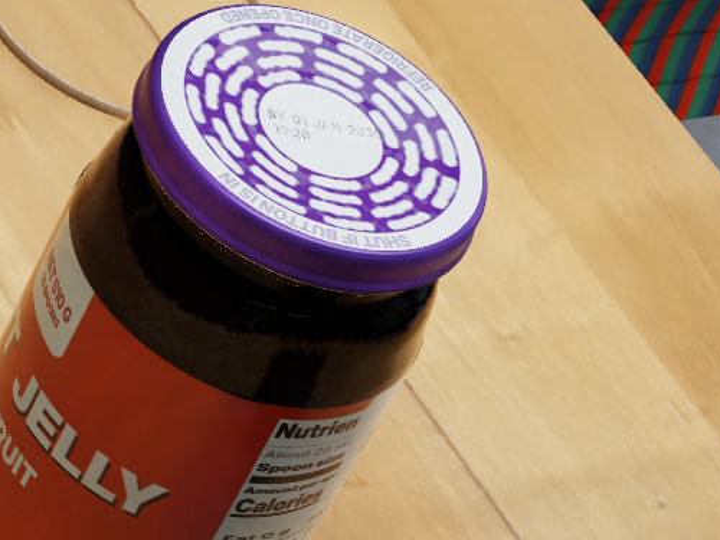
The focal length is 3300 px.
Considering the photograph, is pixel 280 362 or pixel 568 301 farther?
pixel 568 301

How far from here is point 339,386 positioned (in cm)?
59.2

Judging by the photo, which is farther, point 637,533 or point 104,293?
point 637,533

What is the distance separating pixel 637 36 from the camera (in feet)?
6.805

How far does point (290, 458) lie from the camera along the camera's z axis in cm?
60.1

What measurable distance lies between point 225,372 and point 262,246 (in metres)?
0.028

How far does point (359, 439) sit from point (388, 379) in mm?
17

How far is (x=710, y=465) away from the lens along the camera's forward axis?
2.569 ft

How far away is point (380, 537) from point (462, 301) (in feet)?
0.289

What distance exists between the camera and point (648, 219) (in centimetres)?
84.3

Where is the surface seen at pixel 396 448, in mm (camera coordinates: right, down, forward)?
(8, 40, 742)

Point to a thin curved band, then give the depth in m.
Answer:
(7, 41), 0.785 m

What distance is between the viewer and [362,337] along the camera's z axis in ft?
1.928

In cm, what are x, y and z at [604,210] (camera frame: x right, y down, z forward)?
(6.2, -1.5, 83.7)

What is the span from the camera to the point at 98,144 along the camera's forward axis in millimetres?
774

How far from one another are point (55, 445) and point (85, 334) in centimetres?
2.6

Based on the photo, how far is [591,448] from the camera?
77.0cm

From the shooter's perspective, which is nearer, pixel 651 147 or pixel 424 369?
pixel 424 369
